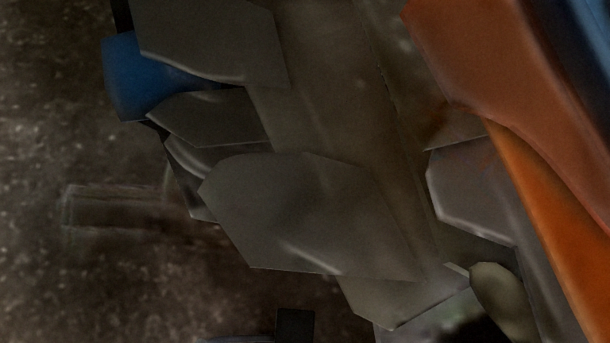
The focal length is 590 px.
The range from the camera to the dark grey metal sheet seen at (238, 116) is 36 cm.
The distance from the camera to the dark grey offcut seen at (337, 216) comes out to 32 cm.
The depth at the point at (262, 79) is 33 cm.
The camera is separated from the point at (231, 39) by 34 cm.
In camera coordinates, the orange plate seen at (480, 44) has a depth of 20 cm.
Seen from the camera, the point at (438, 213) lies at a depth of 30 cm.
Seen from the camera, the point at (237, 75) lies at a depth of 33 cm.
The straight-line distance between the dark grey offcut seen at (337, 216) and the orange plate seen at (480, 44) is 14 cm.
